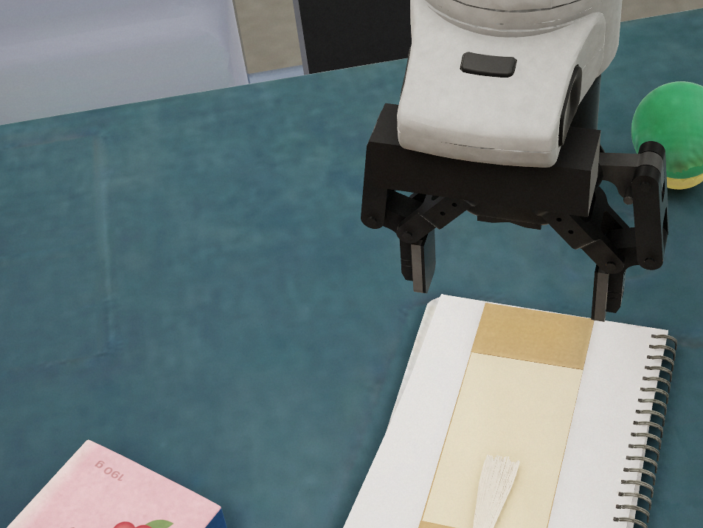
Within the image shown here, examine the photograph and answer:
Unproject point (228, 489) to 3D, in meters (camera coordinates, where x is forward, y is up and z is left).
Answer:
(0.844, -0.133, 0.073)

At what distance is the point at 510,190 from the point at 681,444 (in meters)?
0.317

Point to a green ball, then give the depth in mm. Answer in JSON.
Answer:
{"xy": [688, 105], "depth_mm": 926}

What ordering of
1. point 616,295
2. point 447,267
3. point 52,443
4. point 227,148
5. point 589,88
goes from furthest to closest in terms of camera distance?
point 227,148
point 447,267
point 52,443
point 616,295
point 589,88

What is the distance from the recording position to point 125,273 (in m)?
0.976

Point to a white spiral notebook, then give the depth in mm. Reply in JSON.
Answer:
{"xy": [628, 371], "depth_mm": 862}

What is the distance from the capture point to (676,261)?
93.4 cm

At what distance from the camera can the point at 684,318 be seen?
900mm

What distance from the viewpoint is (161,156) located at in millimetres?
1057

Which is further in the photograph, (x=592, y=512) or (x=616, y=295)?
(x=592, y=512)

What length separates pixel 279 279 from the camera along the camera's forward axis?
3.144 ft

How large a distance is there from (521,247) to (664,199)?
0.296 meters

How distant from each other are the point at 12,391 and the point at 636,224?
0.441 m

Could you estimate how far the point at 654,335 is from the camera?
0.880 meters

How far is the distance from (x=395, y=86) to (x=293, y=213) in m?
0.150

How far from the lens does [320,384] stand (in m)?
0.892

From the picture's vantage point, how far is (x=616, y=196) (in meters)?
0.982

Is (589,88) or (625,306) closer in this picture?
(589,88)

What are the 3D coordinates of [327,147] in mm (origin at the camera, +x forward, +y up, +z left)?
(1046, 85, 18)
